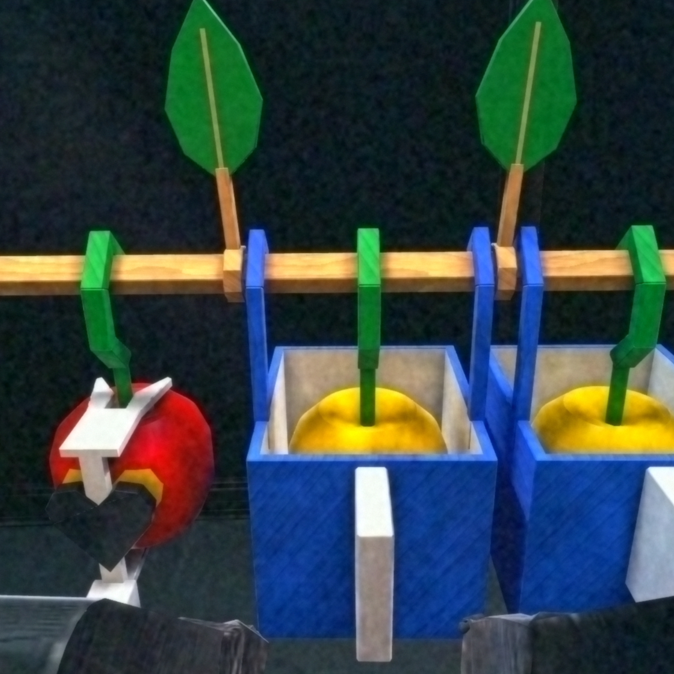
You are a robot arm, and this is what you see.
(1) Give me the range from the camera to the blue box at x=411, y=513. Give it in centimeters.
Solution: 16.6 cm
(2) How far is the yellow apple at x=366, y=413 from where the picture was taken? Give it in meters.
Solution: 0.187 m
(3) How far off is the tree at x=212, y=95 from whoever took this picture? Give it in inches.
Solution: 6.2 in
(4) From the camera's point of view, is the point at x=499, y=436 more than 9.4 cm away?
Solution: yep
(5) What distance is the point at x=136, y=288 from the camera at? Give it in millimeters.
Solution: 174 mm
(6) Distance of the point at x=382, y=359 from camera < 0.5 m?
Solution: yep
